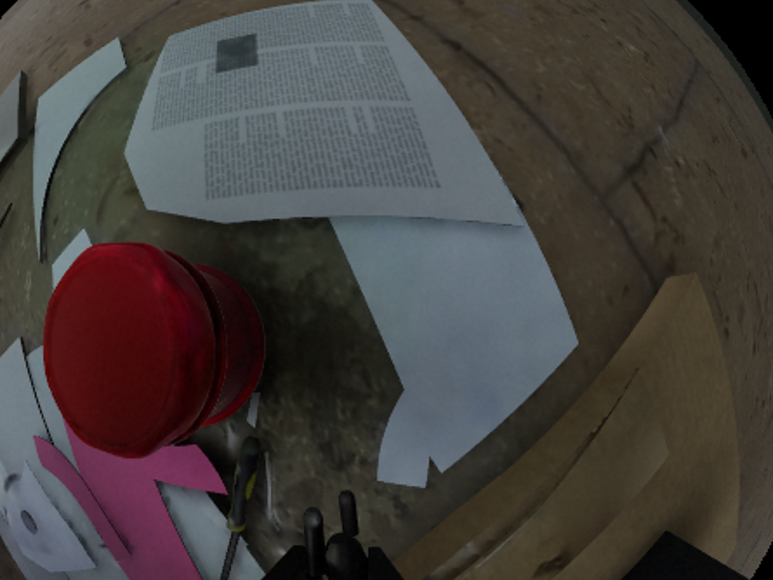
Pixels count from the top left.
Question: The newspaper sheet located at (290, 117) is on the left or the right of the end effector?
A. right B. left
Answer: B

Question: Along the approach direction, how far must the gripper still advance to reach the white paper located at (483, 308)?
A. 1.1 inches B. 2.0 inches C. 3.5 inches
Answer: C

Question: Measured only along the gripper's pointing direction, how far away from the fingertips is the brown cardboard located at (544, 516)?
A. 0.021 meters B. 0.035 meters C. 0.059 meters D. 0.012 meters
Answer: B

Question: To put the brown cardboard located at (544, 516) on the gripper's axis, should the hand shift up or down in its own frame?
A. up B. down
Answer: B

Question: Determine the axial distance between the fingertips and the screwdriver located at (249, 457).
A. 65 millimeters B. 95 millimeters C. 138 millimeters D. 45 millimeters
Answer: A

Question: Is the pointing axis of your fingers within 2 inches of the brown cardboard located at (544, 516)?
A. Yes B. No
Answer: B

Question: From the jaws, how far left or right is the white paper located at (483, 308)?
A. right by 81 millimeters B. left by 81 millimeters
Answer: A

